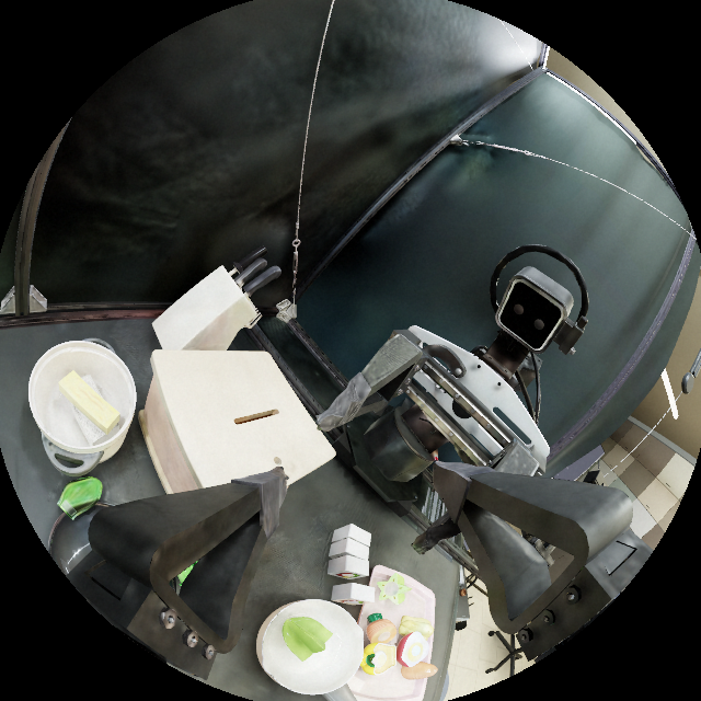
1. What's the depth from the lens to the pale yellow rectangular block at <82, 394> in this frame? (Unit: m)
0.134 m
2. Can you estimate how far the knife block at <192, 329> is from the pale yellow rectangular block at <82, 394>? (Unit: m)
0.167 m
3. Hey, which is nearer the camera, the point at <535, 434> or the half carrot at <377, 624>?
the point at <535, 434>
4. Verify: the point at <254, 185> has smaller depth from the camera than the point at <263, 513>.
nope
